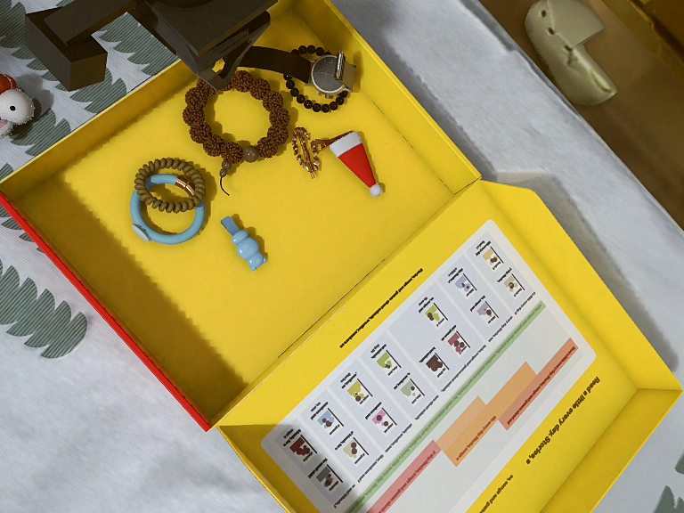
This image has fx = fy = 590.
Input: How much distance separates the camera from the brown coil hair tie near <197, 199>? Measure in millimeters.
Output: 535 millimetres.
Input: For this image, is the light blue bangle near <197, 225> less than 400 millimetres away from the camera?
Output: No.
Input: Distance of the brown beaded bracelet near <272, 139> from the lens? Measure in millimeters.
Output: 567 millimetres.
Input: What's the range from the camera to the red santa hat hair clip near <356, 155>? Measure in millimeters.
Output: 588 millimetres.
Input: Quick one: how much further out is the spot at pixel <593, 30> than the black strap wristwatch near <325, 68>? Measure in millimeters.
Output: 655 millimetres.
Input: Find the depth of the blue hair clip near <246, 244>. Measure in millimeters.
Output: 547 millimetres.
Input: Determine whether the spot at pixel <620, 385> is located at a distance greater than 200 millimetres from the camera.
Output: Yes.
